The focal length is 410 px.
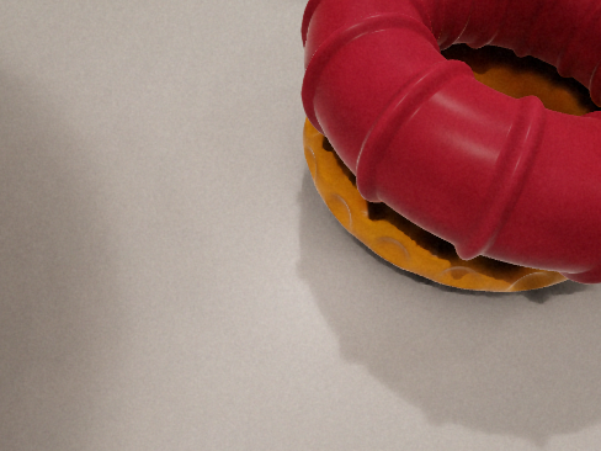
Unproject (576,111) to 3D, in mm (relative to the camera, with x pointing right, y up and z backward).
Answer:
(72, 30, -98)

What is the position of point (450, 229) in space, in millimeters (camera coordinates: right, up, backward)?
(23, -1, -61)

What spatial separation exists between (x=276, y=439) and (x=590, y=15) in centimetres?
11.2

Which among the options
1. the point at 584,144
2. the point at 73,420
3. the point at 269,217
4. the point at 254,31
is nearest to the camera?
the point at 584,144

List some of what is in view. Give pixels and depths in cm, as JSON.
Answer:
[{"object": "red ring", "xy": [520, 200], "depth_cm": 5.3}]

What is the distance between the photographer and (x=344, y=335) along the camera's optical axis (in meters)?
0.089

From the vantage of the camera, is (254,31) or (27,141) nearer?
(27,141)

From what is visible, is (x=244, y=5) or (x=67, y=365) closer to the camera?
(x=67, y=365)

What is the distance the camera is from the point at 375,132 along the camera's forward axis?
60mm

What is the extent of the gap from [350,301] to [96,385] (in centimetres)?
5.3

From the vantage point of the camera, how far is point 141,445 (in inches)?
3.08

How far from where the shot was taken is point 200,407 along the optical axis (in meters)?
0.082

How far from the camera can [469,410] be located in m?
0.079

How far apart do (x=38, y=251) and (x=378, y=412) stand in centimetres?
8.3

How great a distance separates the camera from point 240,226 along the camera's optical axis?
4.14 inches

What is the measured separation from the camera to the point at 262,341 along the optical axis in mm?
88

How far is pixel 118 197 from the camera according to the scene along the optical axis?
0.110 m

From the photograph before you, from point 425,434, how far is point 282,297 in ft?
0.133
